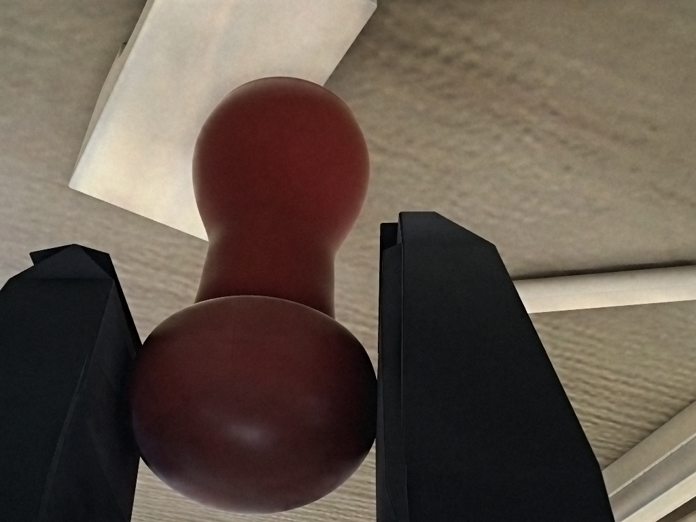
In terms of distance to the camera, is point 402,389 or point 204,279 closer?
point 402,389

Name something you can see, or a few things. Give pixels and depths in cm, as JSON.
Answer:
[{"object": "square wooden stick", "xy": [654, 446], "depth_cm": 26.6}, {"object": "round wooden stick", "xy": [565, 298], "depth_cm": 20.9}, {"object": "dark red knobbed peg", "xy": [274, 163], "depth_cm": 10.5}]

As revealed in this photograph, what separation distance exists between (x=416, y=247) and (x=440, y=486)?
0.03 metres

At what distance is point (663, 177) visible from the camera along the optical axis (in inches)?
7.48

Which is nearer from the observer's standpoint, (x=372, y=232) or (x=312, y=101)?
(x=312, y=101)

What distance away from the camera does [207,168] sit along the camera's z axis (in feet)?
0.36

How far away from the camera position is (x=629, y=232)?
0.665ft

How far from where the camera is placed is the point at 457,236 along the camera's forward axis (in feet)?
0.28

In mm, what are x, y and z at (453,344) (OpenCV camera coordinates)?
(9, 7, 74)

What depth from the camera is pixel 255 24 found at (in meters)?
0.13

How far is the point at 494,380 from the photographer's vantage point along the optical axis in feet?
0.23

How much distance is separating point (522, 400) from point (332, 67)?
78 millimetres

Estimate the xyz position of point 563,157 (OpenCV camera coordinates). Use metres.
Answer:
(0.048, -0.023, 0.186)

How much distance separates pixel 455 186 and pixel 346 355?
11.4 centimetres

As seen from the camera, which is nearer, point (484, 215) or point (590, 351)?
point (484, 215)

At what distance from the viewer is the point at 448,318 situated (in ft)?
0.25

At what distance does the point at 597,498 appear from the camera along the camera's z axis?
6.4cm
